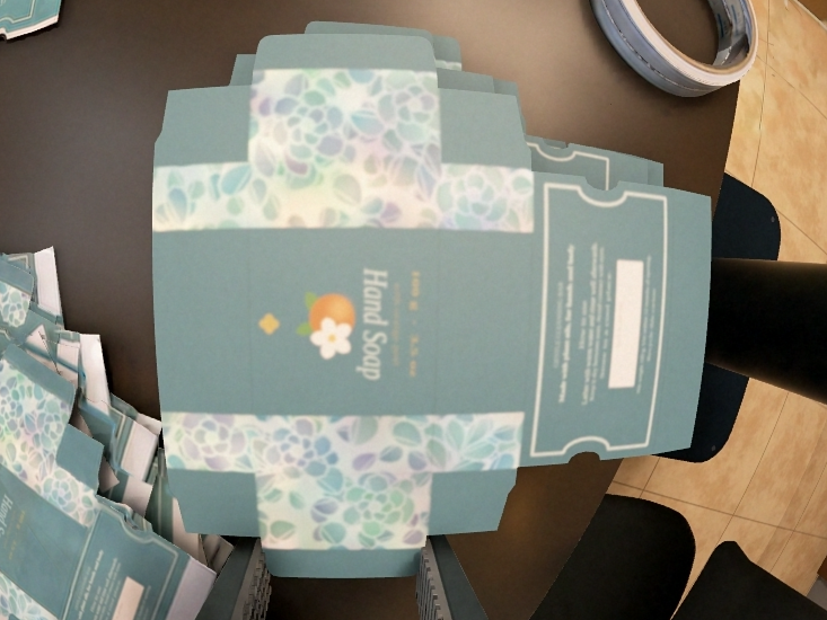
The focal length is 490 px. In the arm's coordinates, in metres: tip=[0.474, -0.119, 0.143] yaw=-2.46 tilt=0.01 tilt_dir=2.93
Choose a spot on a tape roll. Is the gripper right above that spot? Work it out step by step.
Tape roll: at (601, 18)
Where the gripper would land: (344, 472)
Gap right in the picture ~ 0.116 m
Gap up in the picture ~ 0.207 m
Picture right, in the arm's axes = (cos(yaw), sin(yaw)) = (cos(-2.46), sin(-2.46)) = (-0.777, -0.630)
Picture up, in the arm's axes = (-sin(yaw), cos(yaw)) = (0.630, -0.777)
Move = gap right * picture right + gap up * picture up = 0.116 * (-0.777, -0.630) + 0.207 * (0.630, -0.777) = (0.040, -0.234) m
Goal = tip + move = (0.474, -0.119) + (0.040, -0.234) = (0.514, -0.353) m
Distance to move = sqrt(0.040**2 + (-0.234)**2) = 0.237 m
Lined up (within 0.02 m)? 0.237 >= 0.02, so no
